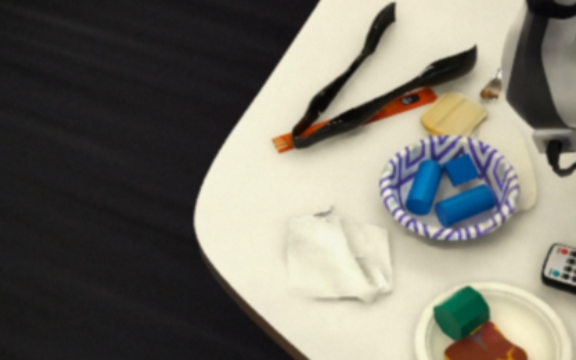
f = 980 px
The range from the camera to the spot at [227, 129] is 2.283 m.
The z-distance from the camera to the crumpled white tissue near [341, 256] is 1.048 m.
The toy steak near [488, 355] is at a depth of 0.970 m.
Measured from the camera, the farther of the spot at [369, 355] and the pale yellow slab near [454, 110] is the pale yellow slab near [454, 110].
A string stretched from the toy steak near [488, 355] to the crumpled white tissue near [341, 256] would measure 0.184 m.
